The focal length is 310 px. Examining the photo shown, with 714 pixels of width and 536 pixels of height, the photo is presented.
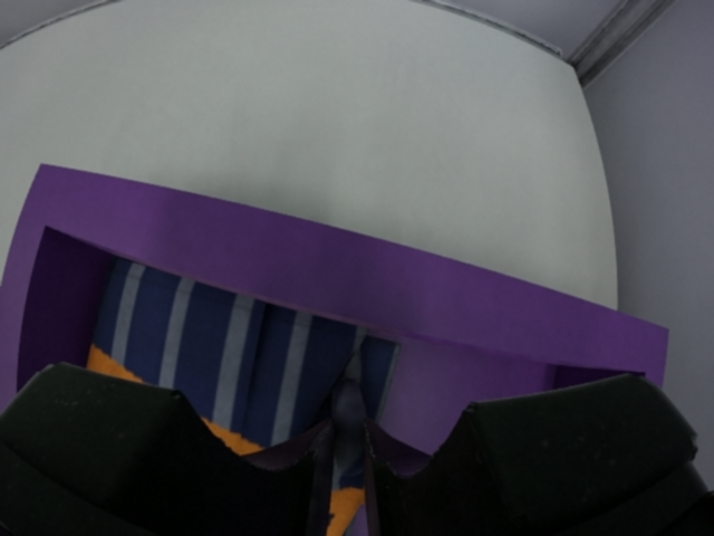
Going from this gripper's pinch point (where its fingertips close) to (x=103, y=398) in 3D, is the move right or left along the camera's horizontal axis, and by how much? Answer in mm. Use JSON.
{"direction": "left", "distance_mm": 16}

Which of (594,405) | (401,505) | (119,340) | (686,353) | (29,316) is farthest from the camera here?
(686,353)

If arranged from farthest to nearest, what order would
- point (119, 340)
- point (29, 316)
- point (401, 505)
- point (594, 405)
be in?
1. point (119, 340)
2. point (29, 316)
3. point (401, 505)
4. point (594, 405)

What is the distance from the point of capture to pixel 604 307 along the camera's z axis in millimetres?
87

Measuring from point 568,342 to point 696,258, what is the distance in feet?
0.640

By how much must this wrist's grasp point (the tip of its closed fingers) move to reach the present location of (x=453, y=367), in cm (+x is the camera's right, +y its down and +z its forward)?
(5.1, -1.0, 2.4)

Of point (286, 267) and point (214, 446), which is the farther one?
point (286, 267)

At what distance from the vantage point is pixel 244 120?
15.5 centimetres

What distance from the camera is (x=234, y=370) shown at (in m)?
0.108

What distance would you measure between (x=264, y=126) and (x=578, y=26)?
13.51 inches

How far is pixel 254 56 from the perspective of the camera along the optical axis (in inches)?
6.48

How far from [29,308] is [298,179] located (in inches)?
5.37

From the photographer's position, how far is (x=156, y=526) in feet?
0.043

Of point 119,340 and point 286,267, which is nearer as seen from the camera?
point 286,267

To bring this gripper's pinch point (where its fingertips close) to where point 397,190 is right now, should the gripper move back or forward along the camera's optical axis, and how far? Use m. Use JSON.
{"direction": "forward", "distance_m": 0.042}

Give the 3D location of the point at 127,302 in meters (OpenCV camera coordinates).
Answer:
(-0.097, 0.014, 0.105)

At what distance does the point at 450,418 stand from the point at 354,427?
0.189 feet

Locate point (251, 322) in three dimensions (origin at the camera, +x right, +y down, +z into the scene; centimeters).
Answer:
(-4.1, 2.1, 11.3)

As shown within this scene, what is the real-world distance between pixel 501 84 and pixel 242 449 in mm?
275

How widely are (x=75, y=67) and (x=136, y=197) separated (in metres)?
0.252

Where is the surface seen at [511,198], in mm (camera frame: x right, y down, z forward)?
(93, -42, 167)

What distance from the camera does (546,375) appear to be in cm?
14.5

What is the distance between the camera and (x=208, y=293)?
0.113 meters

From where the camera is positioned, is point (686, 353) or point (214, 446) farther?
point (686, 353)

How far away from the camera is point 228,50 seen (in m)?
0.164

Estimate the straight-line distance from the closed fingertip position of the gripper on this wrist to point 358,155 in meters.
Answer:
0.126

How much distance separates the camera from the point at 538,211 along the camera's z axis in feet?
0.552
